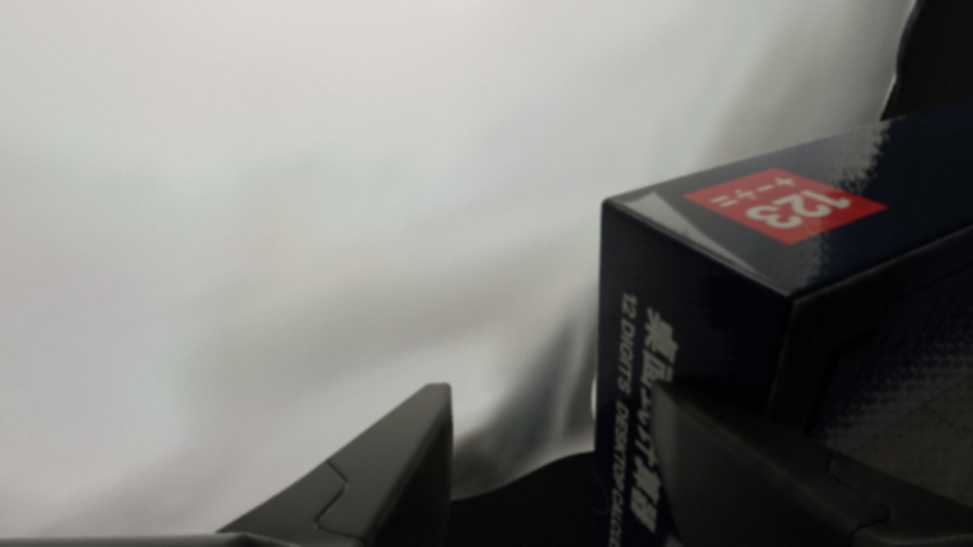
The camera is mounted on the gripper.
Q: If the gripper moves 1.9 centimetres in the direction it points, is it still short of pixel <964, 108>, or not? (Y/N)
A: Y.
Q: In the end effector frame, what up/down move lines me up with pixel <584, 520>?
A: Down by 14.1 centimetres.
Q: I need the approach-axis distance from the fingertips to pixel <946, 366>.
A: Approximately 1.0 centimetres.
Q: How far forward until the jaws are level with pixel <584, 520>?
A: Approximately 15.1 centimetres.
Q: How far should the hand move laterally to line up with pixel <946, 366>?
A: Right by 7.4 centimetres.
Q: Relative to my fingertips, how far to the side is pixel <584, 520>?
A: Right by 3.5 centimetres.
Q: right of the claw: pixel <964, 108>? (Y/N)
A: Y.
